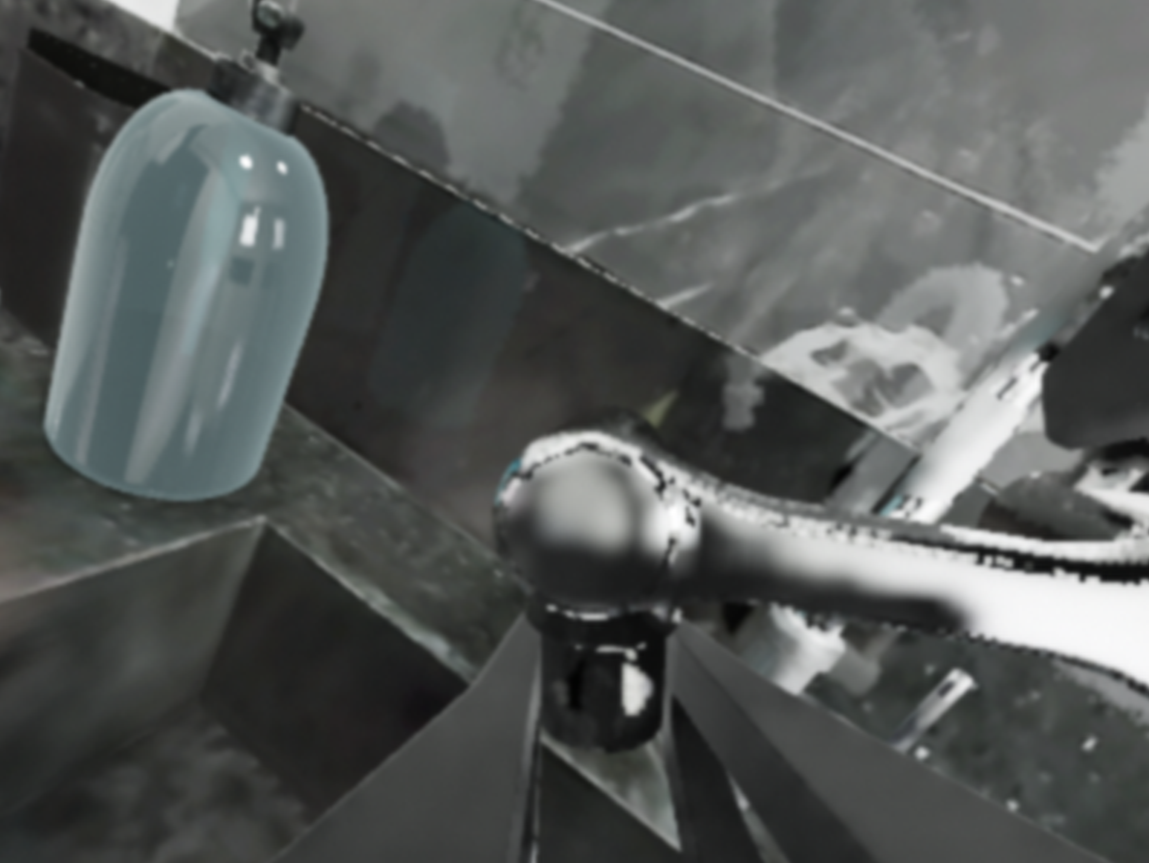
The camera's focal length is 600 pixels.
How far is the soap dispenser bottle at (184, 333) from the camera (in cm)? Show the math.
Physical size ≈ 13.7 cm
Edge pixels: (152, 497), (230, 107)
Apparent size = √((230 - 152)² + (497 - 107)²) = 398 px
Depth = focal length · physical size / apparent size = 600 · 13.7 / 398 = 20.7 cm
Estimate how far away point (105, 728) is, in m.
0.24
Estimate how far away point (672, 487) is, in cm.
6.3
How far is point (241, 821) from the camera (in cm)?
25.1
